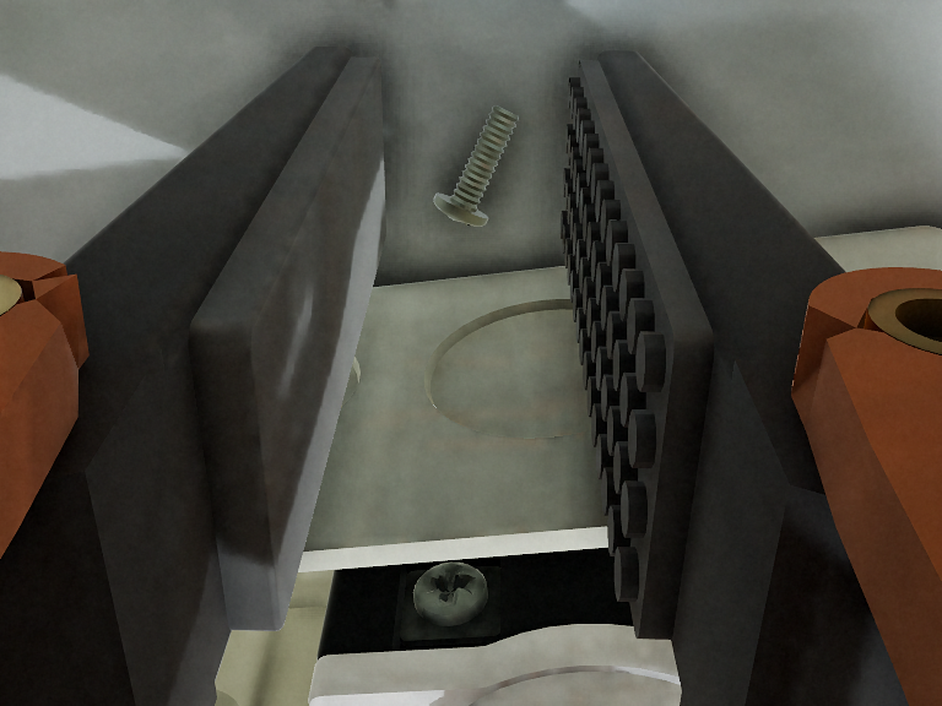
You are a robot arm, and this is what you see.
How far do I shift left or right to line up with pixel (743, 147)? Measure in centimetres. It comes to 3.1 cm right.
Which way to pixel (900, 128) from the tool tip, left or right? That's right.
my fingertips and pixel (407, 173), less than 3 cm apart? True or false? True.
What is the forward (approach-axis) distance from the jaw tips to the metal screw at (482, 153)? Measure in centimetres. Estimated 0.7 cm.
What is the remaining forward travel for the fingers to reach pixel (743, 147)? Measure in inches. Still 0.4 in.
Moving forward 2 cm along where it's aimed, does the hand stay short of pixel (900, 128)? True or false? False.
